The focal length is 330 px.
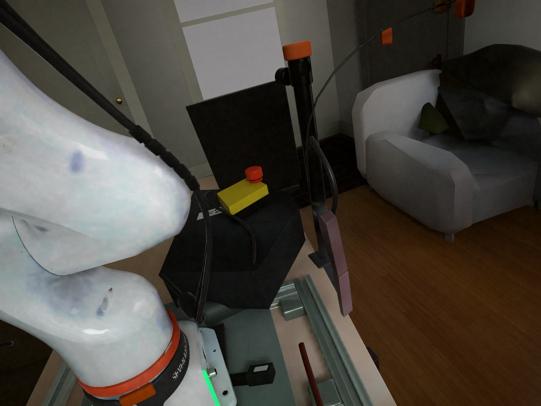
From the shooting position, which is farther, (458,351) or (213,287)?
(458,351)

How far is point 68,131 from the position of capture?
234mm

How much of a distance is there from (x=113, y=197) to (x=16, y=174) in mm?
63

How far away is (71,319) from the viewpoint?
0.999ft

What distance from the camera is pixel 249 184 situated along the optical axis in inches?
29.74

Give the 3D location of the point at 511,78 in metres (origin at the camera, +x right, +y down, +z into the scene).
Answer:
(1.149, -0.593, 1.555)

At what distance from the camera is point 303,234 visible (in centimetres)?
73.7

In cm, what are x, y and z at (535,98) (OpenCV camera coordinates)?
(121.3, -47.8, 149.3)

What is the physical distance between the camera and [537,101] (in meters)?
1.49

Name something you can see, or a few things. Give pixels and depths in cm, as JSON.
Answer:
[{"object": "emergency stop box", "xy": [243, 194], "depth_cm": 71.3}]

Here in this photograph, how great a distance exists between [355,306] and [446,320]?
1.243 feet

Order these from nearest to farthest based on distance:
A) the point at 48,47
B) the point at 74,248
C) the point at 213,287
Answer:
the point at 48,47 < the point at 74,248 < the point at 213,287

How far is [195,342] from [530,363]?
4.263 feet

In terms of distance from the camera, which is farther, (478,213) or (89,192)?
(478,213)

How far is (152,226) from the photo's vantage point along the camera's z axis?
11.04 inches

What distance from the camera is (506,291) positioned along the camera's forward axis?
1447 mm

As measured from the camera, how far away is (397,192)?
6.636ft

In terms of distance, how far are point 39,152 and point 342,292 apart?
40.9cm
